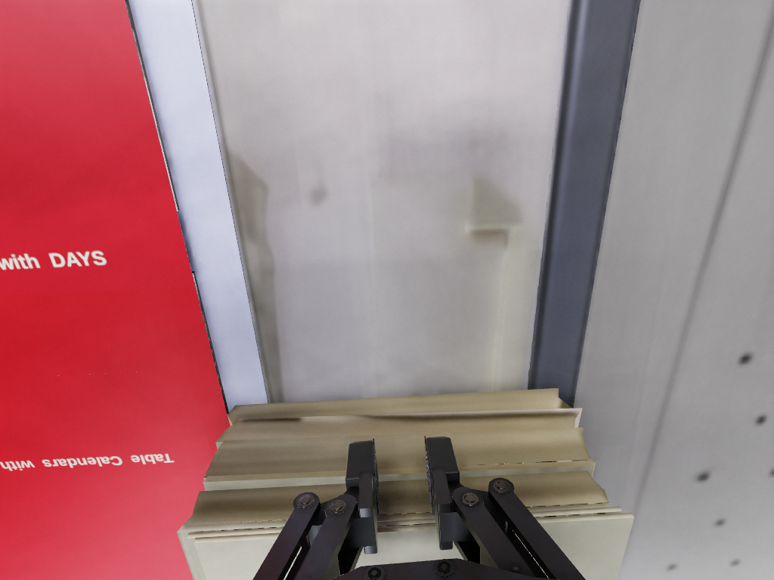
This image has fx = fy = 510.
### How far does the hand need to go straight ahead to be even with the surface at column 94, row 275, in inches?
2 in.

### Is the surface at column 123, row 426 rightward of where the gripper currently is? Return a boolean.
False

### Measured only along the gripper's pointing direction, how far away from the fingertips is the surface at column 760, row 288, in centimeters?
6 cm.

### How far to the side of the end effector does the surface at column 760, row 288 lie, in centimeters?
16 cm right.

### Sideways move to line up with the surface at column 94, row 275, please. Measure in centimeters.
12 cm left.

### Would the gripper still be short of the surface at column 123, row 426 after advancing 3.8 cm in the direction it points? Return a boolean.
True

